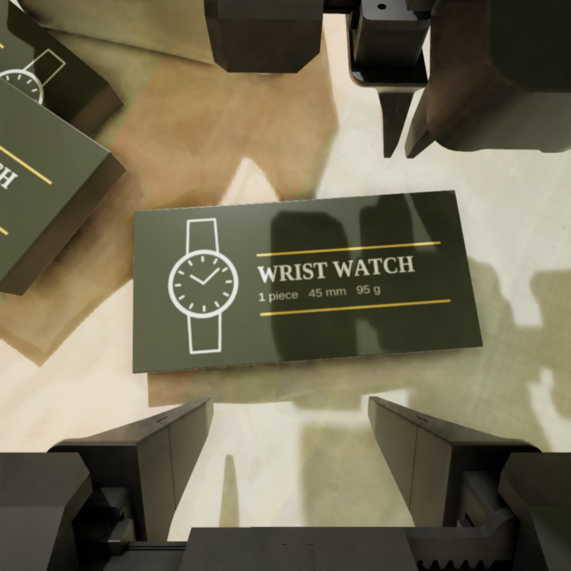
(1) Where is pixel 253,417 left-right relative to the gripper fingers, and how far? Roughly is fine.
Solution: 2 centimetres to the left
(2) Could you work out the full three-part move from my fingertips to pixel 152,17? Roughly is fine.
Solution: 9 centimetres to the left, 22 centimetres up and 9 centimetres forward
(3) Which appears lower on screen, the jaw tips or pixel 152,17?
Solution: the jaw tips
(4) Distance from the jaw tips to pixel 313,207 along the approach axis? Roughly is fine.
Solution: 6 centimetres
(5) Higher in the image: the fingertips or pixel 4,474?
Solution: the fingertips
